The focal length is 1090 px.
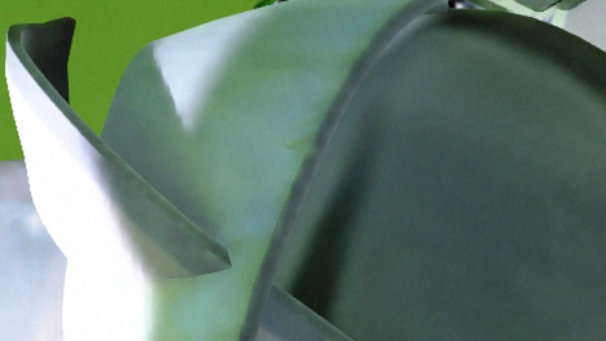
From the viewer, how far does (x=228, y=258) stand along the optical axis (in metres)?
0.143

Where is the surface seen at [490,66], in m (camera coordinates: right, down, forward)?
(0.031, -0.017, 0.180)

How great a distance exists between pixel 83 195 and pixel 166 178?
1.3 centimetres

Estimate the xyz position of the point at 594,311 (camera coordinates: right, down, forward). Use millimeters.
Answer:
(45, 22, 167)

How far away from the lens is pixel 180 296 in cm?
15.1

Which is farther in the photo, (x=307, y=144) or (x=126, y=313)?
(x=126, y=313)

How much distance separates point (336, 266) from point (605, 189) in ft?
0.164

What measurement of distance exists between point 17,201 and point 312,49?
90 millimetres

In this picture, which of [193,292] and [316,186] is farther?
[316,186]

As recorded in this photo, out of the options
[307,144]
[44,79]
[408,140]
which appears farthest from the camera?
[408,140]

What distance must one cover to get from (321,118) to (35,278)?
3.55 inches

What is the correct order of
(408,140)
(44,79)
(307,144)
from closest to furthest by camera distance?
1. (307,144)
2. (44,79)
3. (408,140)

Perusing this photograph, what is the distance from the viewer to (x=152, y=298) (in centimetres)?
15.8

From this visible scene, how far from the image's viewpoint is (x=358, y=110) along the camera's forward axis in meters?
0.192

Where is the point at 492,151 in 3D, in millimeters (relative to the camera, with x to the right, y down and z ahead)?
(31, -3, 177)

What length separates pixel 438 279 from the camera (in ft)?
0.598

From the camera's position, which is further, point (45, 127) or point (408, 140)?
point (408, 140)

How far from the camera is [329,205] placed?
19.4 centimetres

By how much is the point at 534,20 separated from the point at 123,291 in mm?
79

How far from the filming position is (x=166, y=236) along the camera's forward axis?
14.8cm

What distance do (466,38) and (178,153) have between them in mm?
54

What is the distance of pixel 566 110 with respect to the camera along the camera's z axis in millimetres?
173

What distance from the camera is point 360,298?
190mm
